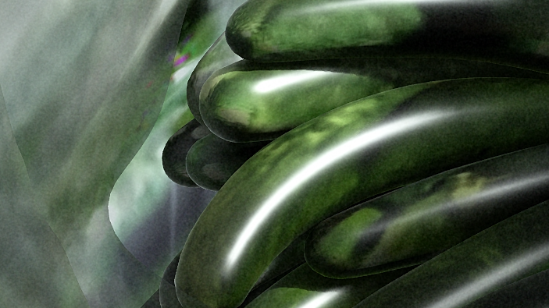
| sensor-to-point at (284, 224) distance | 0.667 metres |
| the point at (372, 122) observed depth | 0.696 metres |
| the point at (281, 118) z-depth | 0.694 metres |
| depth of the point at (349, 54) | 0.703 metres |
